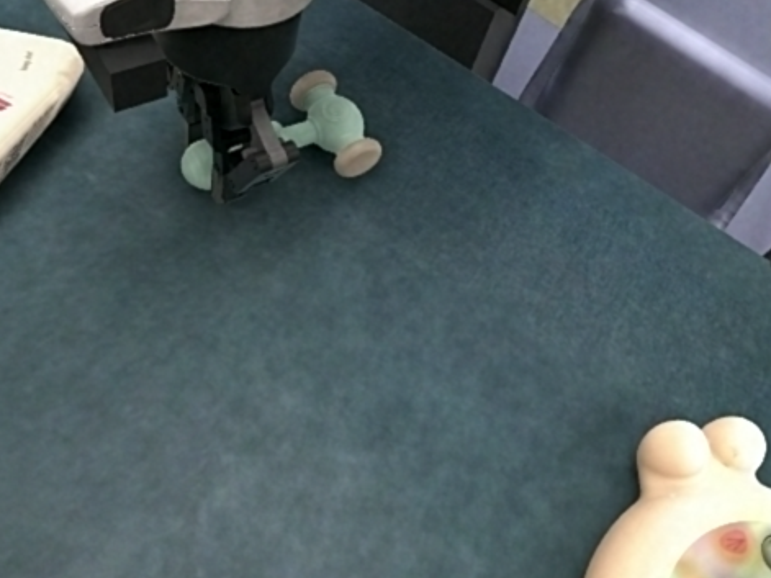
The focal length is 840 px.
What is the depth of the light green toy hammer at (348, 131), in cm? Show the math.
Real size ~ 7.5 cm
Opposite edges: (289, 96), (381, 152)
Size in the image = sqrt((381 - 289)**2 + (152 - 96)**2) = 108 px
Depth = focal length * real size / size in the image = 840 * 7.5 / 108 = 58.3 cm
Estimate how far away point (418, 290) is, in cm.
55.4
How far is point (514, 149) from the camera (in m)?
0.634
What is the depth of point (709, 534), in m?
0.472
